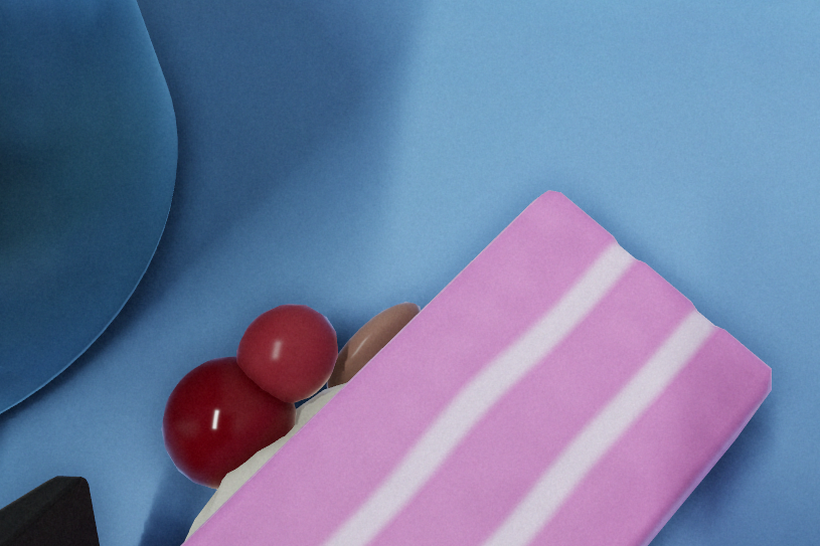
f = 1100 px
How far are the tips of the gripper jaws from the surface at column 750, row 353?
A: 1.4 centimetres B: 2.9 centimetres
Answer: B
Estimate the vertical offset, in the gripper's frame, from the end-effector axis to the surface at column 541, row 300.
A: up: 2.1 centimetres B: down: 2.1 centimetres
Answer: A
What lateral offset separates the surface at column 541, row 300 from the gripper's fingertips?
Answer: Right: 0.3 centimetres.
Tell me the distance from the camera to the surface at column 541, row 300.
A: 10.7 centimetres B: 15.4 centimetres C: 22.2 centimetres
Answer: A
